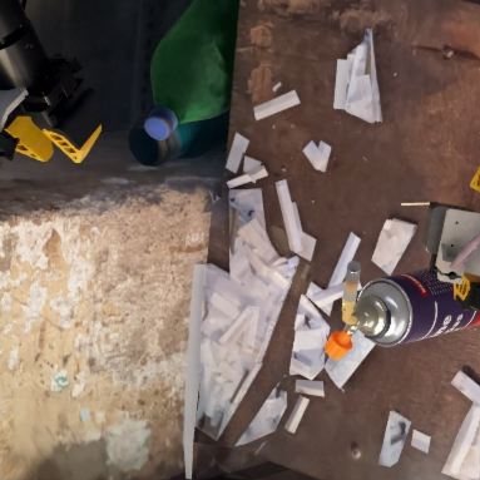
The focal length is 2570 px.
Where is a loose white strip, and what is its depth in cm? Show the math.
Pixel: (281, 187)
Edges: (282, 180), (298, 251)
Apparent span = sqrt((298 - 282)^2 + (251 - 180)^2) = 73 px
Physical span ≈ 7.4 cm
Depth = focal length * physical span / apparent span = 2570 * 7.4 / 73 = 260.5 cm
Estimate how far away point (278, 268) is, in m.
2.612
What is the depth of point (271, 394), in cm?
264.3
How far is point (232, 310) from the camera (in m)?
2.640
